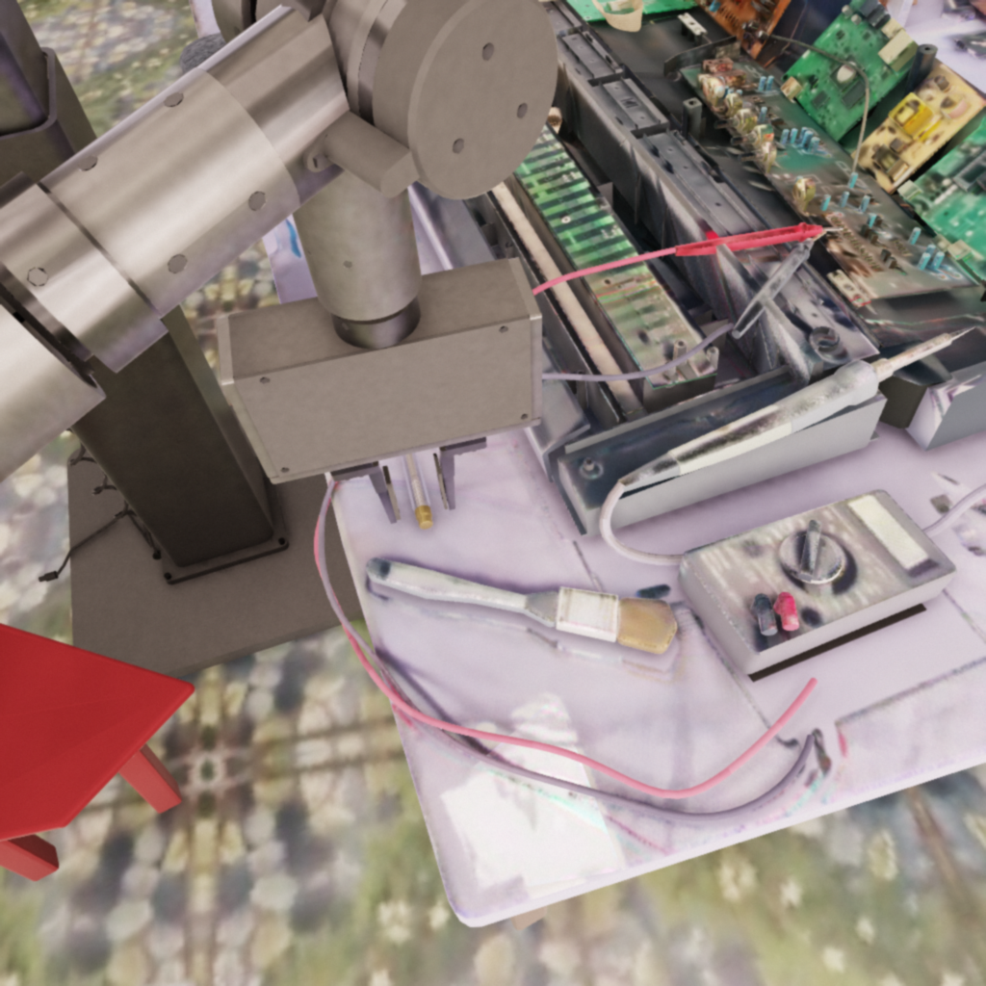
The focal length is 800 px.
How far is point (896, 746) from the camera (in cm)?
42.9
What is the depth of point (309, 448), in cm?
41.3
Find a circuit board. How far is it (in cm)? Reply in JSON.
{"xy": [802, 153], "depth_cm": 67.8}
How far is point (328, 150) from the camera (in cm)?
22.3
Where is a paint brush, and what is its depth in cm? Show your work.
Pixel: (609, 622)
Edge pixels: (372, 557), (676, 630)
Size in pixels = √((676 − 372)² + (630 − 557)²) = 313 px
True size ≈ 18.8 cm
Distance from the camera = focal length × true size / size in pixels = 800 × 18.8 / 313 = 48.1 cm
